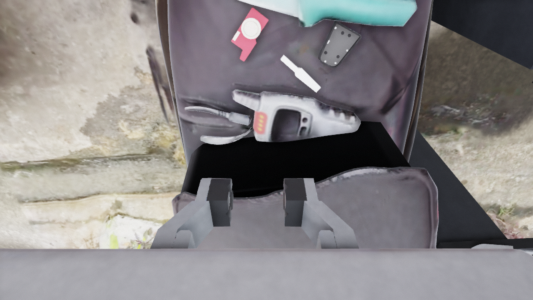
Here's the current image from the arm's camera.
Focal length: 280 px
(1) Which way should I jog the tool to line it up with the dark gray tapered plate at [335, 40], left or right?
Solution: right
(2) What's the distance between the gripper's fingertips and the white pry strip? I need it in m. Leave out the unit.
Solution: 0.171
(3) fingertips to the dark gray tapered plate, forward component along the approach axis only? I need it in m. Leave out the unit.
Solution: 0.168
(4) Moving forward 0.08 m along where it's aimed, does the hand stay short of the surface at [306, 161]?
Solution: Yes
(5) Sideways adjustment for the surface at [238, 165]? I need it in m. Leave out the unit. Positive means left.
Solution: 0.025
(6) Tell me the distance from the camera to the surface at [371, 129]. I need it in m. Leave out the unit.
Solution: 0.307
(7) Looking at the gripper, is the surface at [371, 129] off to its left or its right?
Solution: right
(8) With respect to the gripper, is the surface at [306, 161] located on the left or on the right?
Solution: right
